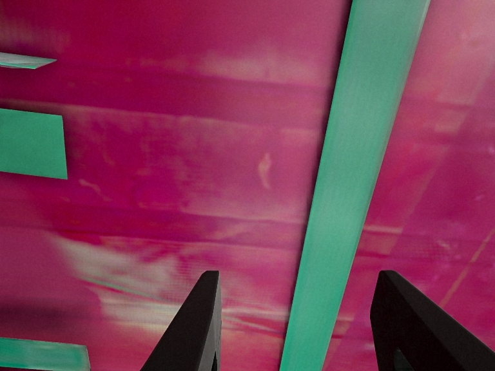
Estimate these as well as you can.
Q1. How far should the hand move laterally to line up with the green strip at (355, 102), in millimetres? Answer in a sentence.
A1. The lateral shift required before the jaws line up with the green strip at (355, 102) is 14 mm right.

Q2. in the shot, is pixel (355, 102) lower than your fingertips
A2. No.

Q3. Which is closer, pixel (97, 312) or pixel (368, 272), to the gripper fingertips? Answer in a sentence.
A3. Weighing pixel (97, 312) against pixel (368, 272), the one closer to the hand is pixel (368, 272).

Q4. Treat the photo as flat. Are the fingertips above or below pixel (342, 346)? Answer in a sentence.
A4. The fingertips appear above pixel (342, 346) in the photo.

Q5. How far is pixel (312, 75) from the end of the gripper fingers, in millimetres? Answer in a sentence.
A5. Measured at the fingertips, my distance to pixel (312, 75) is 48 mm.

